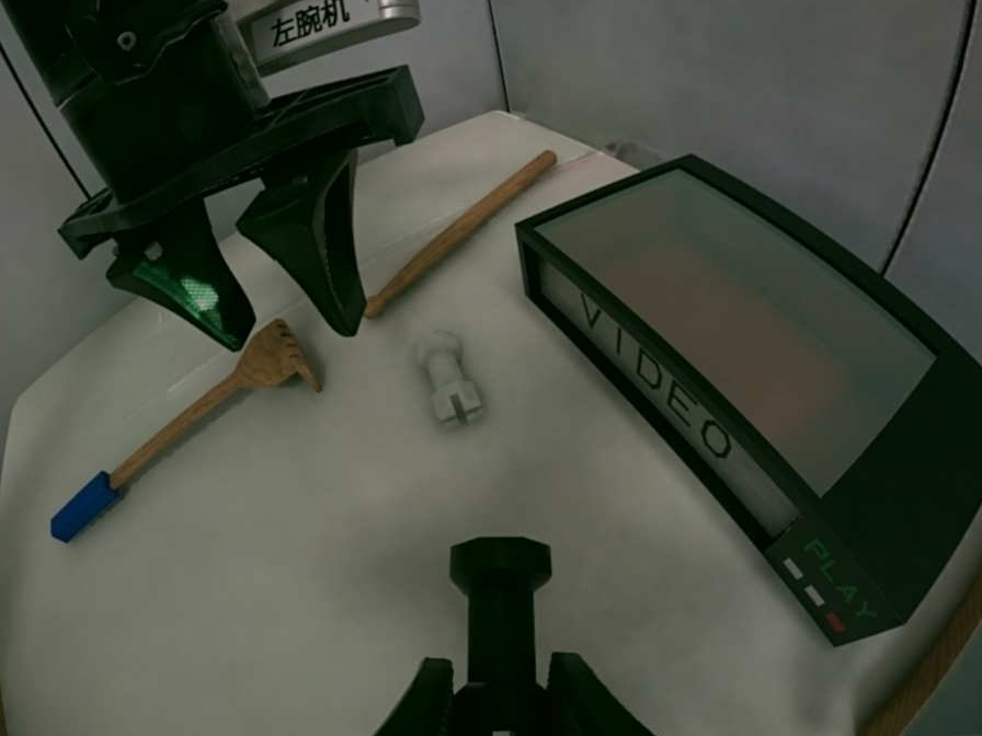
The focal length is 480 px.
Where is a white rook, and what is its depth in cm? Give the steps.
Pixel: (453, 402)
Edge pixels: (429, 331), (462, 418)
Size in pixels = sqrt((462 - 429)**2 + (418 - 331)**2) = 93 px
Real size ~ 4.5 cm
Distance from the camera = focal length * real size / size in pixels = 480 * 4.5 / 93 = 23.2 cm
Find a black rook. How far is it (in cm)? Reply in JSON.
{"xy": [480, 567], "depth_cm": 9.3}
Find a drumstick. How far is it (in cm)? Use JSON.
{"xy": [488, 209], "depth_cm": 31.0}
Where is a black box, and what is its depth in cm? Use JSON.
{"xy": [788, 380], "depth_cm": 15.5}
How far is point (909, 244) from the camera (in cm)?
18.5
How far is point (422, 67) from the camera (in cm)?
37.3
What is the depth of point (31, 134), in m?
0.217
